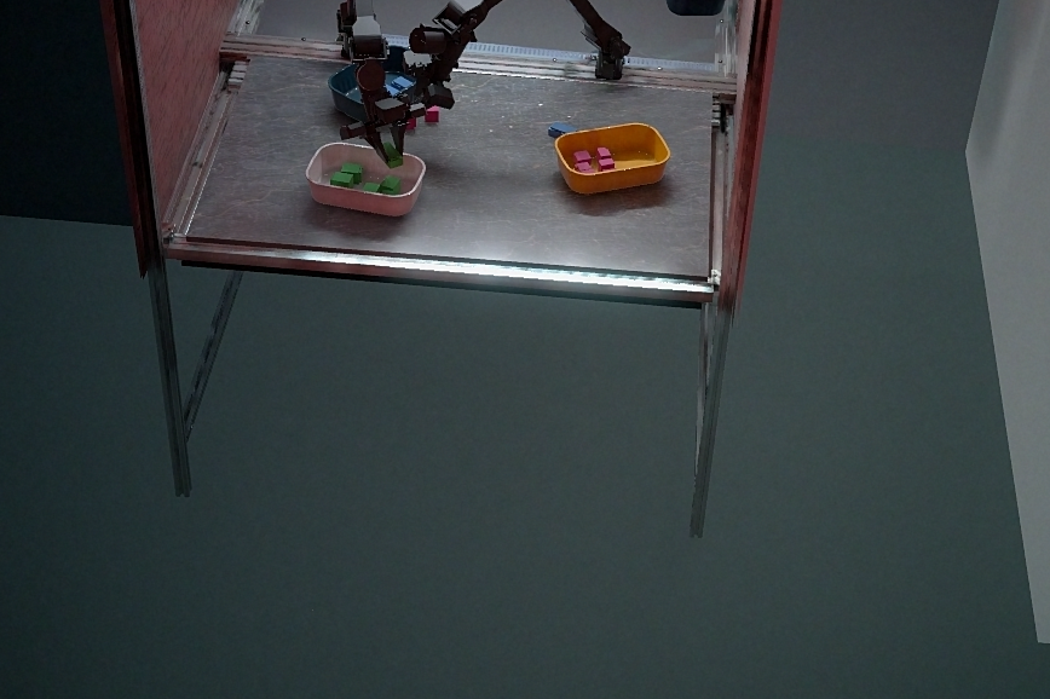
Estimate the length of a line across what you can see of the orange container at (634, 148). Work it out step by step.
Physical size: about 24.8 cm
Edges: (559, 166), (668, 149)
Size in the image = sqrt((668 - 559)^2 + (166 - 149)^2) = 110 px
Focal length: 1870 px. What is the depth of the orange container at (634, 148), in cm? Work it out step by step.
Depth = focal length * physical size / size in the image = 1870 * 24.8 / 110 = 421.6 cm
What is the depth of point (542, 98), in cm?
440.2
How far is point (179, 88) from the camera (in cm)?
409.3
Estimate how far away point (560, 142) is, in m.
4.176
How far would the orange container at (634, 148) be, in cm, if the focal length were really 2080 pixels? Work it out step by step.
Depth = focal length * physical size / size in the image = 2080 * 24.8 / 110 = 468.9 cm
